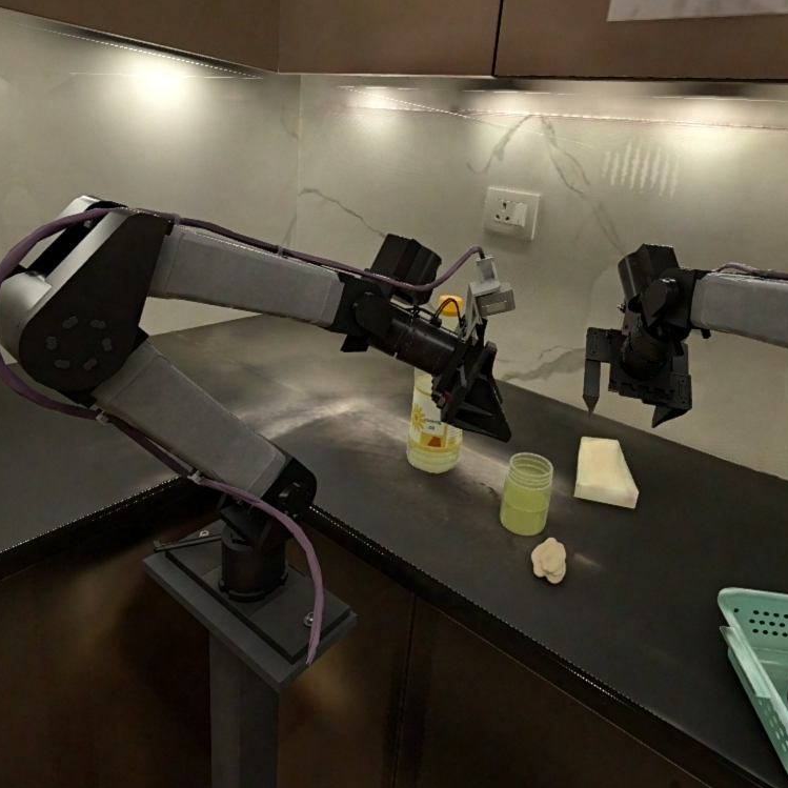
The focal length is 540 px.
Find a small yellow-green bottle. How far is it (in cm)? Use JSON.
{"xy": [522, 520], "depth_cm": 69.0}
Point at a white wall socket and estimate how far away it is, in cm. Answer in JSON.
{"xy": [507, 216], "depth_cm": 111.0}
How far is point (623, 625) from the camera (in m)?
0.58
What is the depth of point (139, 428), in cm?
41.2
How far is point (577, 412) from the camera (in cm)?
108.2
